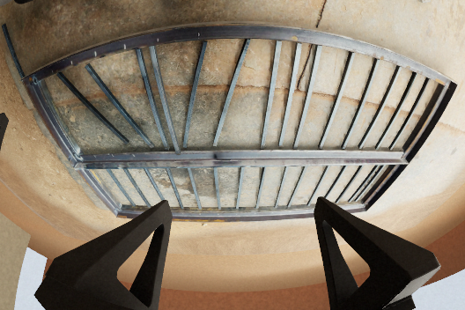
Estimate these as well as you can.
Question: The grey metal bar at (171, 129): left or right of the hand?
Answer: Left

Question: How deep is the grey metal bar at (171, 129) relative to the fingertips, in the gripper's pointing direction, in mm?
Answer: About 352 mm

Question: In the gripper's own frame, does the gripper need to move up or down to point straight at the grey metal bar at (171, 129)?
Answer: Down

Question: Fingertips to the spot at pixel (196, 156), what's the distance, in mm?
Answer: About 444 mm

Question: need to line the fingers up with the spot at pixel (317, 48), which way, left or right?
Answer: Right

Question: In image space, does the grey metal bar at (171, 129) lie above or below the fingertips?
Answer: Above

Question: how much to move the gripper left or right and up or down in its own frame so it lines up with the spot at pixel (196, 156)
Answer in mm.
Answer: Left 118 mm, down 178 mm

